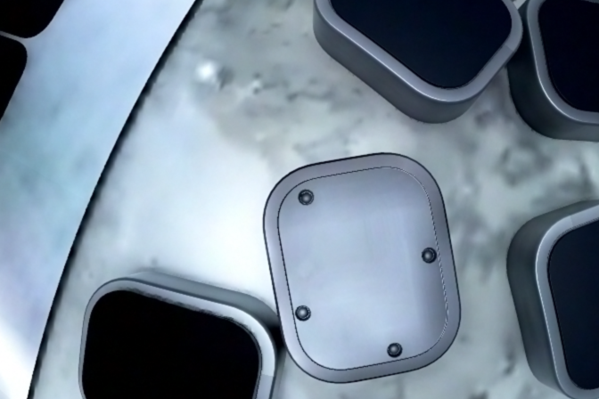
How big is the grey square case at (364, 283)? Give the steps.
Actual span: about 6.1 cm
Opposite edges: (343, 157), (381, 377)
Apparent span = sqrt((381 - 343)^2 + (377 - 157)^2) = 223 px
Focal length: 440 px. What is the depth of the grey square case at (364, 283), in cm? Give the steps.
Depth = focal length * actual span / apparent span = 440 * 6.1 / 223 = 12.0 cm
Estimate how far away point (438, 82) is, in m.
0.114
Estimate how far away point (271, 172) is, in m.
0.137
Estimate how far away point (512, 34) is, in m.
0.116
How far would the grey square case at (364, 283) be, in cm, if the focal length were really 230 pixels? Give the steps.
Depth = focal length * actual span / apparent span = 230 * 6.1 / 223 = 6.3 cm
